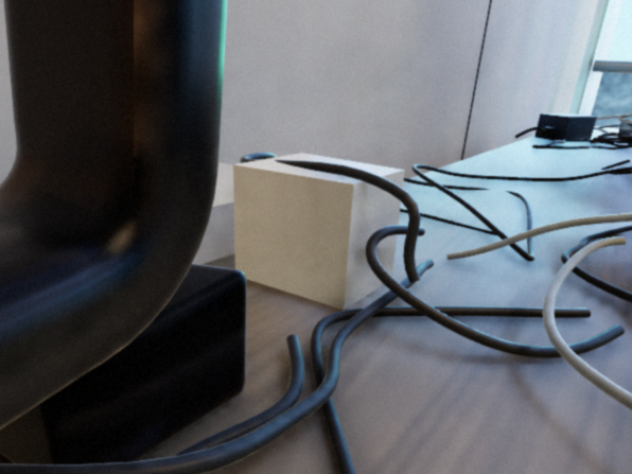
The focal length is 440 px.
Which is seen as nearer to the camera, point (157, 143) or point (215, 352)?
point (157, 143)

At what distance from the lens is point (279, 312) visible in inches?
6.90

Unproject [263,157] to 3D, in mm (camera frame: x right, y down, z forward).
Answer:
(-27, -41, 228)

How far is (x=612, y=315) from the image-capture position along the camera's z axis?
0.628 ft

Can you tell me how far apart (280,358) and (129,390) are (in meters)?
0.06

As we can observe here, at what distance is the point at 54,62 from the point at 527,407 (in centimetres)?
14.4

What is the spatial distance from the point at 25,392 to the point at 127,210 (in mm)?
22

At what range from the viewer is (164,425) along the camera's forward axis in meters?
0.11

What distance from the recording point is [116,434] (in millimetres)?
97

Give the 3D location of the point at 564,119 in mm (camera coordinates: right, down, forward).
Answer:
(416, -197, 746)

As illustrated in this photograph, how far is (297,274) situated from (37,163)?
0.13 meters

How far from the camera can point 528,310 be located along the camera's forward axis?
7.14 inches

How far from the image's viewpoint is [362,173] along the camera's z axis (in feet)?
0.53

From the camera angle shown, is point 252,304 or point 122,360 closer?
point 122,360

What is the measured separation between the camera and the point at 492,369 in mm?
150

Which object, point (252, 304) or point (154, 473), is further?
point (252, 304)

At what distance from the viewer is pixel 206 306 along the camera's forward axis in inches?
4.21
